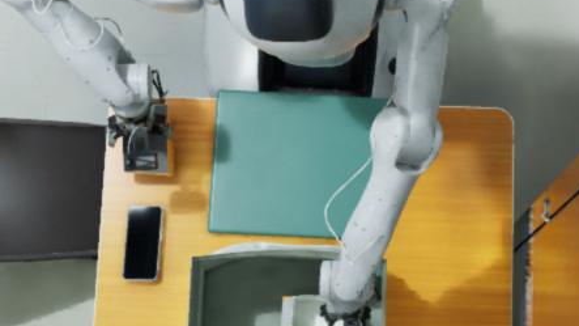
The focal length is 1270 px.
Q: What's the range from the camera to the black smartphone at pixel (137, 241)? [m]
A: Roughly 2.82 m.
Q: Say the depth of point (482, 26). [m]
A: Roughly 3.69 m.
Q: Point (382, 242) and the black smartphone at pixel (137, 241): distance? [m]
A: Roughly 0.66 m.
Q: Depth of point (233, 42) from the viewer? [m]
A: Roughly 3.33 m.
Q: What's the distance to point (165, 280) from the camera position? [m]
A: Roughly 2.82 m.
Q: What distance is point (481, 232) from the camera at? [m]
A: Roughly 2.82 m.
